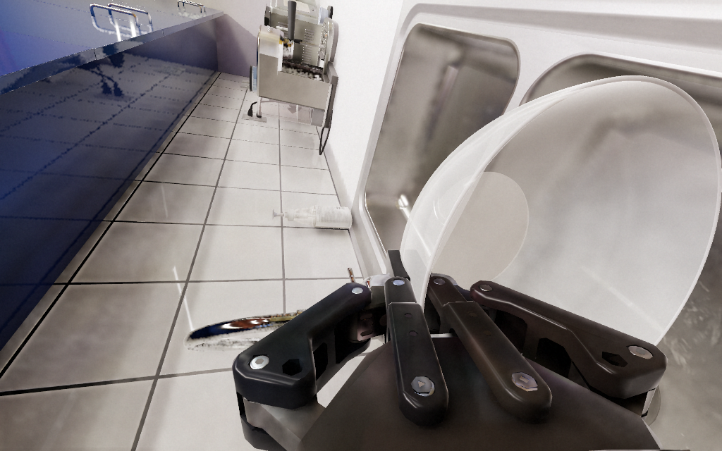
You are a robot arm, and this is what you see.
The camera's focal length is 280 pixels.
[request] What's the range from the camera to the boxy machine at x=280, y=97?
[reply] ~1120 millimeters
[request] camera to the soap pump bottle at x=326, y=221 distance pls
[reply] ~810 millimeters
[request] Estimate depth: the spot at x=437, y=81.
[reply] ~624 millimeters
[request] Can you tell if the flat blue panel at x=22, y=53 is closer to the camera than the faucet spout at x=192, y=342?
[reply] no
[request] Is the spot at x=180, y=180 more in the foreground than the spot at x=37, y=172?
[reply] no
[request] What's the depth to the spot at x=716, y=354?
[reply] ~244 millimeters
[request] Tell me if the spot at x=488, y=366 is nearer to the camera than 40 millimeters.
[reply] no
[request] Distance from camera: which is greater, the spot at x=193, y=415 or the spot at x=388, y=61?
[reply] the spot at x=388, y=61
